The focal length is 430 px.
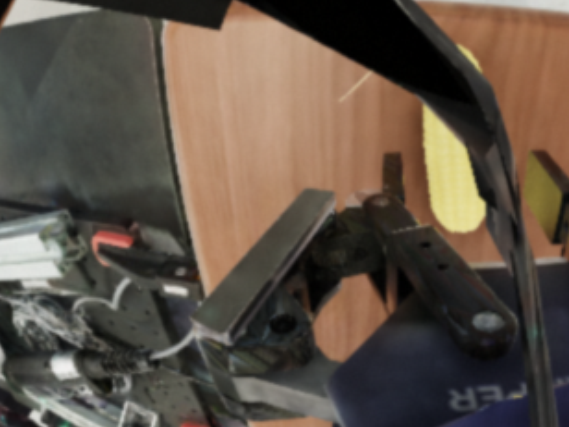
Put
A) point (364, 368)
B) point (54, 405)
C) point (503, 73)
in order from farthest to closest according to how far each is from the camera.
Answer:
point (54, 405), point (503, 73), point (364, 368)

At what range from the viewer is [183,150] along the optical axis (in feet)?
0.752

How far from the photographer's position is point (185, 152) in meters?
0.229

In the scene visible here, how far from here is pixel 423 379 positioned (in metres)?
0.069

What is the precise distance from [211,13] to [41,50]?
1.086ft

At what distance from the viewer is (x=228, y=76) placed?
0.201m

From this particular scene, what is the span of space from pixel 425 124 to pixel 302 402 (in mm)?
132

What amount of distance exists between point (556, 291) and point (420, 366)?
1.45 inches

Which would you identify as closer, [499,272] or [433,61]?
[433,61]

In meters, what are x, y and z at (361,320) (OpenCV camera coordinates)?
(0.046, 0.069, 0.264)

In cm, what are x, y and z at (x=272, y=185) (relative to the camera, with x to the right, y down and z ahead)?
(-0.6, -1.4, 22.7)

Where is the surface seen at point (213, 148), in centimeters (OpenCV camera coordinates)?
(-3.8, -3.3, 22.4)

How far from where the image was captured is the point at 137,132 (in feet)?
0.931

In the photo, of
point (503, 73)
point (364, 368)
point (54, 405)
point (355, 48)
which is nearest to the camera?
point (355, 48)

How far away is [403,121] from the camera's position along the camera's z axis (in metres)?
0.192

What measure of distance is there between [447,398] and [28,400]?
805mm

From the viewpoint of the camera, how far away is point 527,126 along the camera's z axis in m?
0.178

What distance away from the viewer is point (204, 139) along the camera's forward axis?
222 millimetres

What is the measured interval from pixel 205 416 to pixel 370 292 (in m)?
0.299

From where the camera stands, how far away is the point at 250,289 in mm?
89

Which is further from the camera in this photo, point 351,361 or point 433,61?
point 351,361

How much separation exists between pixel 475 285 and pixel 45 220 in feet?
1.097
